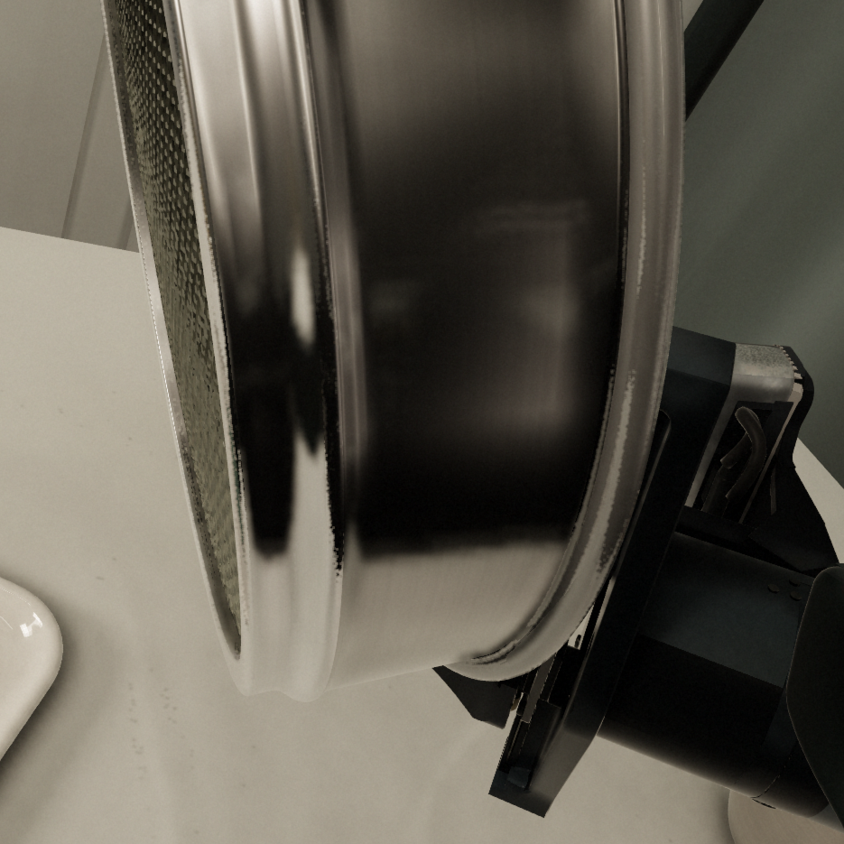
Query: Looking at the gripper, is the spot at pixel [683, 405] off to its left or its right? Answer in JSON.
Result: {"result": "right"}
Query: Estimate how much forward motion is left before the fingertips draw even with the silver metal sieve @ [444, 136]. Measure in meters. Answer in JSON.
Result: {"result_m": 0.007}
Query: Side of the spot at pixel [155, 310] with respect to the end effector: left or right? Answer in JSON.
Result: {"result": "left"}
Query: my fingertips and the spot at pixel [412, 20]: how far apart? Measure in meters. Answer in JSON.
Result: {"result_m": 0.066}
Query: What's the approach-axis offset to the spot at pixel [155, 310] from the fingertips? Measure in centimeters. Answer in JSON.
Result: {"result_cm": 16.6}
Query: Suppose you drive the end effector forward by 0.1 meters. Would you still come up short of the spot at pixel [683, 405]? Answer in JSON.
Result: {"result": false}
